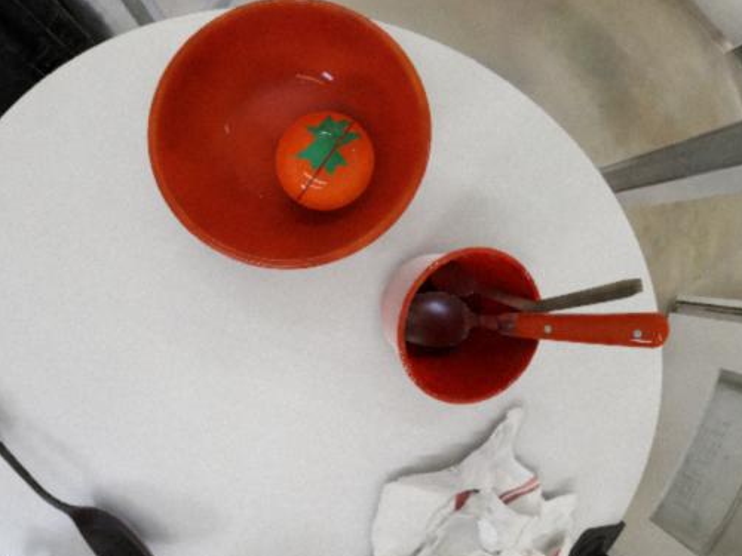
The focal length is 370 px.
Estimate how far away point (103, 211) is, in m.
0.26
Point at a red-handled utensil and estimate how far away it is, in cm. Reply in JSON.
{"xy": [448, 313], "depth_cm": 23.9}
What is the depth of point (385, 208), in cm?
20.8
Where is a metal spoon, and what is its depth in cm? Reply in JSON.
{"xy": [465, 286], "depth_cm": 22.8}
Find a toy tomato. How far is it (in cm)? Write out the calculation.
Location: (321, 144)
Opposite edges: (324, 112), (324, 210)
Apparent size = 210 − 112 = 98 px
Real size ≈ 5.7 cm
Distance from the camera = focal length × real size ÷ apparent size = 370 × 5.7 ÷ 98 = 21.5 cm
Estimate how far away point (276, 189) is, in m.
0.24
